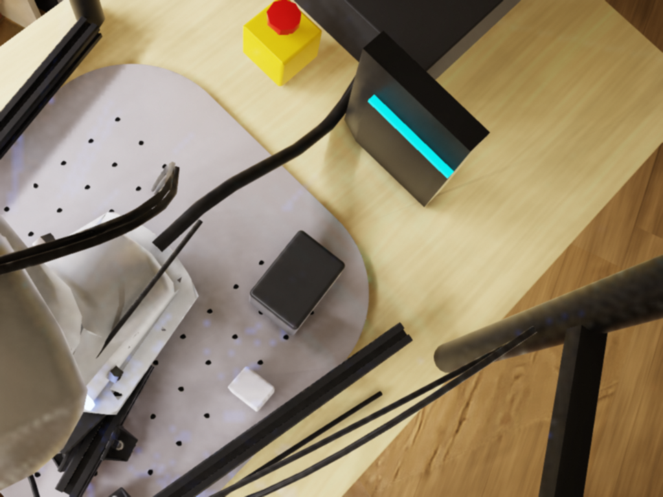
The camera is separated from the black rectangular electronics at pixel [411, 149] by 774 mm.
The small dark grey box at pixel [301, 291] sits 752 mm from the camera.
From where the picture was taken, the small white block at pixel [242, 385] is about 728 mm away.
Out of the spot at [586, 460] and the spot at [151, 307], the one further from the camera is the spot at [151, 307].
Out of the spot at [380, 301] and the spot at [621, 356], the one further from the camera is the spot at [621, 356].
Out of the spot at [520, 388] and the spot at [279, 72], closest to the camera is the spot at [279, 72].
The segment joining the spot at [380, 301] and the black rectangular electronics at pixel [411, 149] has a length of 181 mm.
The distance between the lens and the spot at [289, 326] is 747 mm.
